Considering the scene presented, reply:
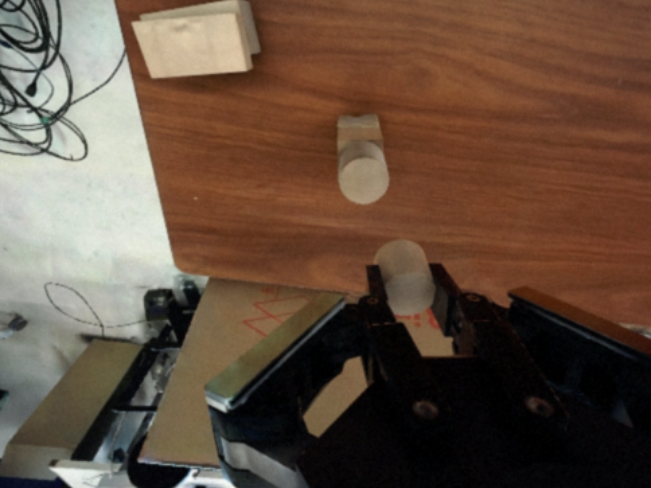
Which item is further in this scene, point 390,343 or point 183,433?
point 183,433

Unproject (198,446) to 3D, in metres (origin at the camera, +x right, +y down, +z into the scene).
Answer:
(-0.105, 0.170, 0.263)

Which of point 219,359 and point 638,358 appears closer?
point 638,358

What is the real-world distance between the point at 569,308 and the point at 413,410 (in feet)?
0.245

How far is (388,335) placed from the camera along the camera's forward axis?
0.096 m

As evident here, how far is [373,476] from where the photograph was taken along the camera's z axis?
0.204ft

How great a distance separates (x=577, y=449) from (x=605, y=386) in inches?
1.96

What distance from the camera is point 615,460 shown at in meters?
0.061

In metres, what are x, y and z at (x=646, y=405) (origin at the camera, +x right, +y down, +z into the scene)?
(0.080, 0.040, 0.073)

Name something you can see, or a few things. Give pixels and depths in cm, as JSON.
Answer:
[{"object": "wooden cylinder block", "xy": [405, 289], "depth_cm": 15.0}, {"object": "flat wooden block", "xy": [164, 39], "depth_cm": 18.7}]

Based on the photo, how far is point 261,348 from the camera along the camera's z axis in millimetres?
94

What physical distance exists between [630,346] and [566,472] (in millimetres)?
73

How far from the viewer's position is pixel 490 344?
0.088 metres

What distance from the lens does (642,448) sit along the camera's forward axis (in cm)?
6.4

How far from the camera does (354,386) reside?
1.001 feet

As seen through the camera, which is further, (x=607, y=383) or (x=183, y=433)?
(x=183, y=433)

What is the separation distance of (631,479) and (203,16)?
23.5cm

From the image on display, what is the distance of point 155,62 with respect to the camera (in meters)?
0.194
